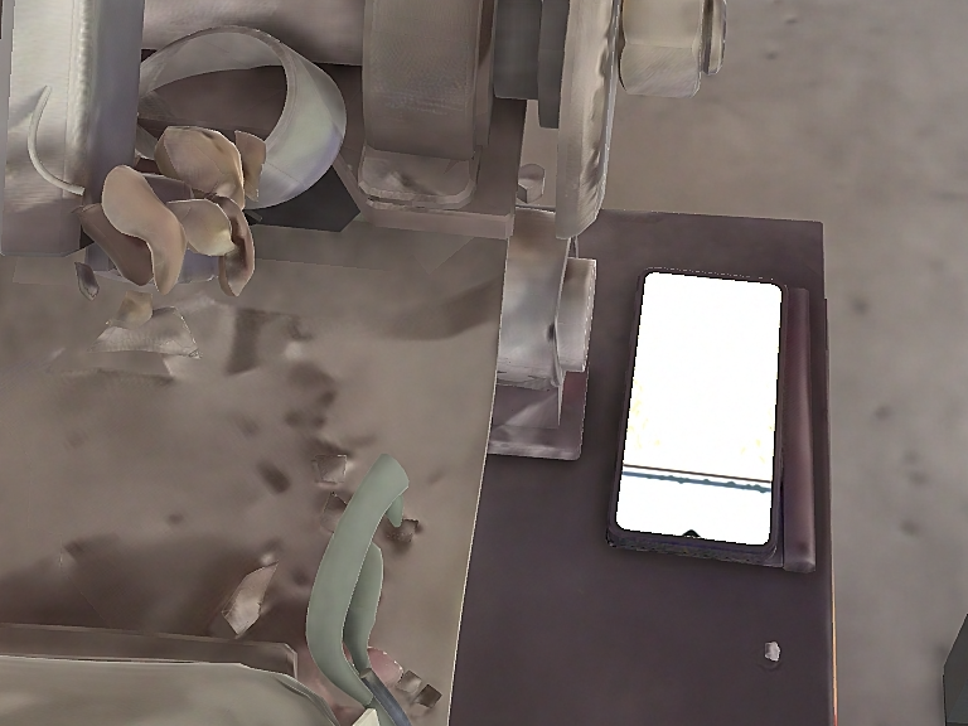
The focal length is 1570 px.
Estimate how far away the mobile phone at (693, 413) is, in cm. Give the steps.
True size ≈ 8.9 cm
Opposite edges: (621, 405), (811, 428)
Size in pixels = √((811 − 621)² + (428 − 405)²) = 191 px
Distance = focal length × true size / size in pixels = 1570 × 8.9 / 191 = 73.2 cm
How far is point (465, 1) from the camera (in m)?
0.424
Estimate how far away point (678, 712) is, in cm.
65.6
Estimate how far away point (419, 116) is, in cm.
44.1
